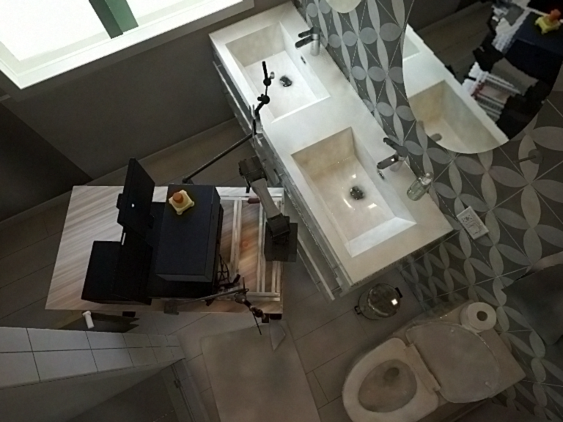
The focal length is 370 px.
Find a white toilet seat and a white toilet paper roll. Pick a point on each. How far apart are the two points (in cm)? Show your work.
White toilet seat: pixel (420, 399), depth ≈ 176.1 cm
White toilet paper roll: pixel (470, 319), depth ≈ 153.7 cm
Offset across the image ≈ 47.1 cm
Depth offset = 176.1 - 153.7 = 22.4 cm
Distance = sqrt(offset across the image^2 + depth offset^2) = sqrt(47.1^2 + 22.4^2) = 52.2 cm
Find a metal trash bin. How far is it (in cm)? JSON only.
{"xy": [383, 305], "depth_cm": 204.5}
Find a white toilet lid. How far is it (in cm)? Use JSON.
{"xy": [462, 356], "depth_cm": 157.8}
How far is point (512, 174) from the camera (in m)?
1.128
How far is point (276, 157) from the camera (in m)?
1.775
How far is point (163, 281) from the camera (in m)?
1.590
